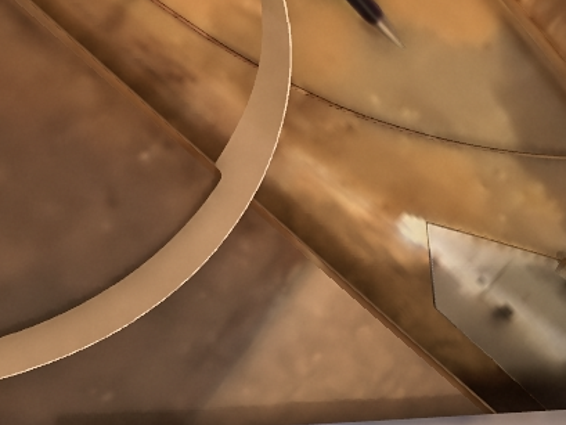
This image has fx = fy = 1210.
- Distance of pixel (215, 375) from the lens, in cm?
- 41.9 cm
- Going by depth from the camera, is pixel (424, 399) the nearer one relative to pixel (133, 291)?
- no
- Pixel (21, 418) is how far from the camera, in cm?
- 39.8 cm
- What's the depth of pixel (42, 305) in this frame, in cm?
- 38.9 cm
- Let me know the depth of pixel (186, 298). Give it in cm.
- 40.5 cm
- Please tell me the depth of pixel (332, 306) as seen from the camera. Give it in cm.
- 42.6 cm
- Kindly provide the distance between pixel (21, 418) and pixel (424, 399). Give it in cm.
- 15.0 cm
